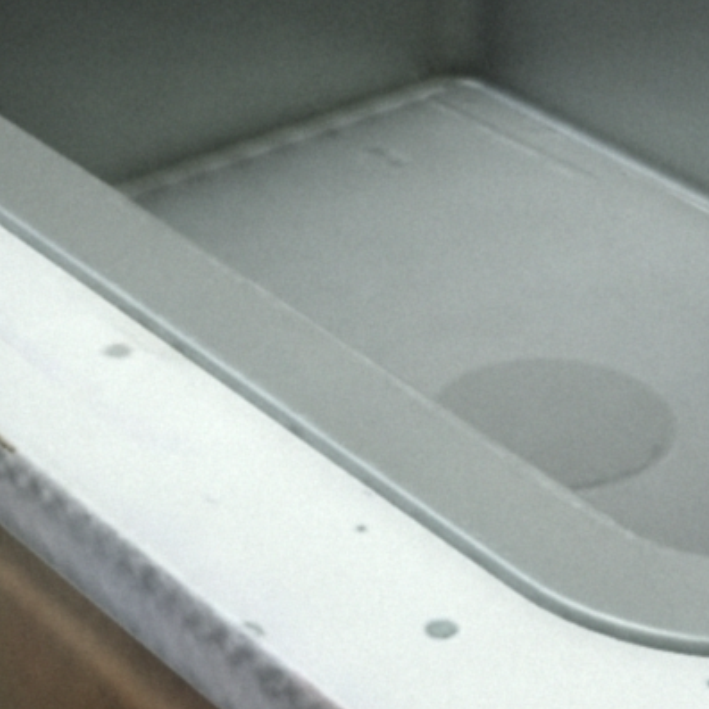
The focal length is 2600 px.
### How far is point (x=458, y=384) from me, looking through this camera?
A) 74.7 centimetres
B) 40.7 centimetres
B) 40.7 centimetres

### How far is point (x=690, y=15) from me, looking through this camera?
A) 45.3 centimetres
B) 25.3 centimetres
A) 45.3 centimetres

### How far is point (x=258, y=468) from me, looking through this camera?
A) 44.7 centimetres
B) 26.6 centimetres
B) 26.6 centimetres

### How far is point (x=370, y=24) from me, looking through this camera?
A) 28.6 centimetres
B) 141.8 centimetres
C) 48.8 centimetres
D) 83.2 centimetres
C) 48.8 centimetres

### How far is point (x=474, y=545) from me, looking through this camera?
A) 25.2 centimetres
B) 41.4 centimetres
A) 25.2 centimetres

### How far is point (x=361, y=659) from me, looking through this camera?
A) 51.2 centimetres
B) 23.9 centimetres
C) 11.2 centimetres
B) 23.9 centimetres

